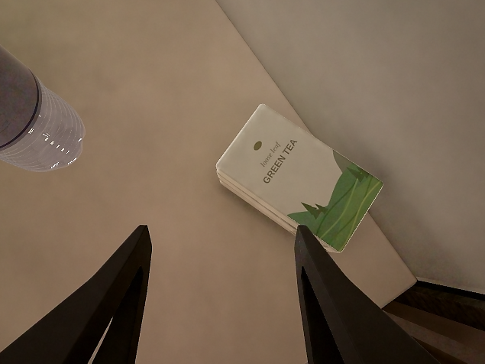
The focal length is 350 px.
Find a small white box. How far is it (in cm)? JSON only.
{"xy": [284, 155], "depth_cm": 23.5}
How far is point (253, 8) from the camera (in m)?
0.279
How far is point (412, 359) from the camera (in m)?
0.073
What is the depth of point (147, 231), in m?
0.132
